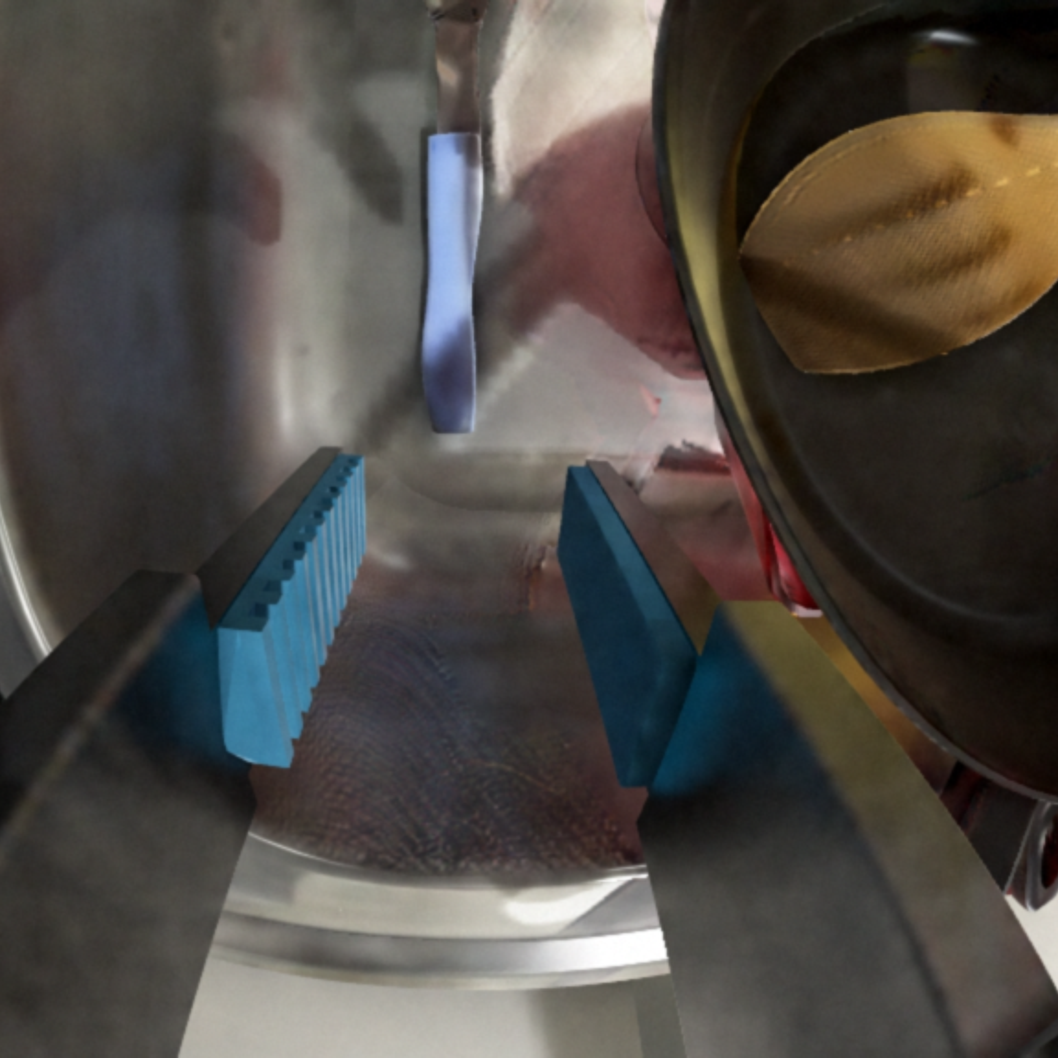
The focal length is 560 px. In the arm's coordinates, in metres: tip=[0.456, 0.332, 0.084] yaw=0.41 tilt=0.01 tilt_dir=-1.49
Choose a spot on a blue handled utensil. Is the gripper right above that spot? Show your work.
Blue handled utensil: pixel (454, 129)
Going straight down, the gripper lands at: (468, 388)
Offset right in the image ≈ -0.009 m
Offset up in the image ≈ 0.085 m
Image right, in the arm's axes = (cos(yaw), sin(yaw)) = (cos(0.41), sin(0.41)) = (0.917, 0.399)
Image up, in the arm's axes = (-sin(yaw), cos(yaw)) = (-0.399, 0.917)
Move = offset right * image right + offset up * image up = -0.009 * (0.917, 0.399) + 0.085 * (-0.399, 0.917) = (-0.042, 0.074) m
New position = tip + move = (0.456, 0.332) + (-0.042, 0.074) = (0.414, 0.406) m
Length of the move = sqrt((-0.042)^2 + 0.074^2) = 0.085 m
Lined up (within 0.02 m)? 0.085 >= 0.02, so no
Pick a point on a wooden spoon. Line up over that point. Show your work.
Wooden spoon: pixel (924, 256)
Going straight down, the gripper lands at: (468, 388)
Offset right in the image ≈ 0.098 m
Offset up in the image ≈ 0.058 m
Image right, in the arm's axes = (cos(yaw), sin(yaw)) = (cos(0.41), sin(0.41)) = (0.917, 0.399)
Image up, in the arm's axes = (-sin(yaw), cos(yaw)) = (-0.399, 0.917)
Move = offset right * image right + offset up * image up = 0.098 * (0.917, 0.399) + 0.058 * (-0.399, 0.917) = (0.067, 0.092) m
New position = tip + move = (0.456, 0.332) + (0.067, 0.092) = (0.523, 0.424) m
Length of the move = sqrt(0.067^2 + 0.092^2) = 0.114 m
Lined up to begin with (within 0.02 m)? 0.114 >= 0.02, so no
